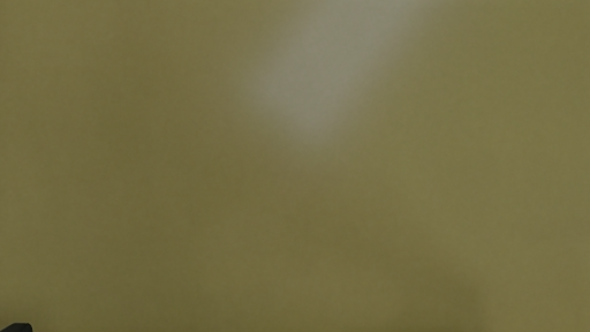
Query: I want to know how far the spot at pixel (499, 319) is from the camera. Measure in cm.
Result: ~11.8 cm
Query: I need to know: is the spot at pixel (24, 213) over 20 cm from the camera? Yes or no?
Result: no
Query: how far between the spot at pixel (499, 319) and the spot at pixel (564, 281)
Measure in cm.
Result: ~1.5 cm
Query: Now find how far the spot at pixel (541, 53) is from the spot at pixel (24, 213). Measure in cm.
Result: ~10.1 cm
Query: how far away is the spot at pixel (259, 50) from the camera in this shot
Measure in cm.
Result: ~10.7 cm
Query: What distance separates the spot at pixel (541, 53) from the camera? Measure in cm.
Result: ~10.8 cm
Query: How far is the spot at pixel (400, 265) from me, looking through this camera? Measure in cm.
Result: ~11.6 cm
